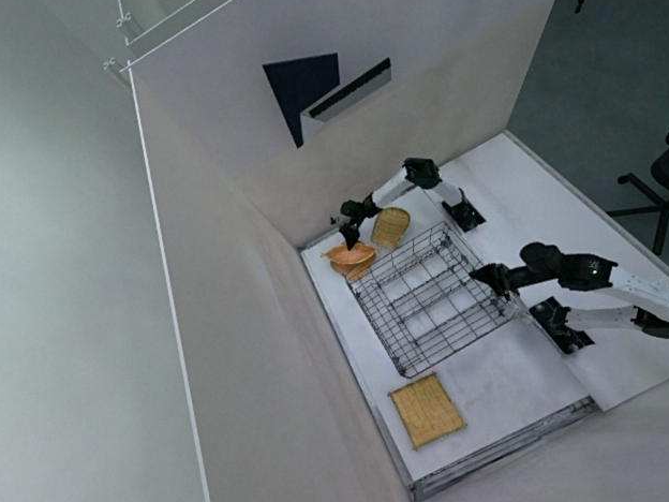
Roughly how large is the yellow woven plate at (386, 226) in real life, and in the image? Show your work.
True size ≈ 21.5 cm
Edge pixels: (384, 246), (397, 207)
Size in pixels = √((397 - 384)² + (246 - 207)²) = 41 px
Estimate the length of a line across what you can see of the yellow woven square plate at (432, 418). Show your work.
True size ≈ 21.0 cm
Edge pixels: (402, 422), (451, 399)
Size in pixels = √((451 - 402)² + (422 - 399)²) = 54 px
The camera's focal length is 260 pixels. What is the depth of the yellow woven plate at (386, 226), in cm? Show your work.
Depth = focal length × true size / size in pixels = 260 × 21.5 / 41 = 136.3 cm
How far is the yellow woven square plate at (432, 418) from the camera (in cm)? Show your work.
Depth = focal length × true size / size in pixels = 260 × 21.0 / 54 = 101.1 cm
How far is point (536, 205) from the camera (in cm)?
116.1
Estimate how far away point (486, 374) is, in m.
1.004
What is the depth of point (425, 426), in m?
0.988
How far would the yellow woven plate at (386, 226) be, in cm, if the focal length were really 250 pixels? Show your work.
Depth = focal length × true size / size in pixels = 250 × 21.5 / 41 = 131.1 cm
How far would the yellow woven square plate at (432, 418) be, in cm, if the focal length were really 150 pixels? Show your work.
Depth = focal length × true size / size in pixels = 150 × 21.0 / 54 = 58.3 cm
